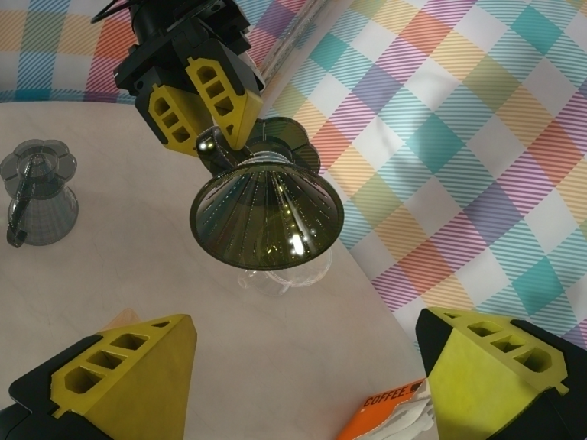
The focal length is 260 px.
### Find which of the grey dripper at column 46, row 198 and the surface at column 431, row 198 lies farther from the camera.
the surface at column 431, row 198

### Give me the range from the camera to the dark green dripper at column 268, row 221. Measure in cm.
22.2 centimetres

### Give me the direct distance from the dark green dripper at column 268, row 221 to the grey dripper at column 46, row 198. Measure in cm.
22.8 centimetres

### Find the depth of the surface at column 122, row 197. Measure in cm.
31.7 centimetres

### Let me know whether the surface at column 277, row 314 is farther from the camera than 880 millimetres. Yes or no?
no

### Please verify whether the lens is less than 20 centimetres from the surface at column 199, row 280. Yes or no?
no

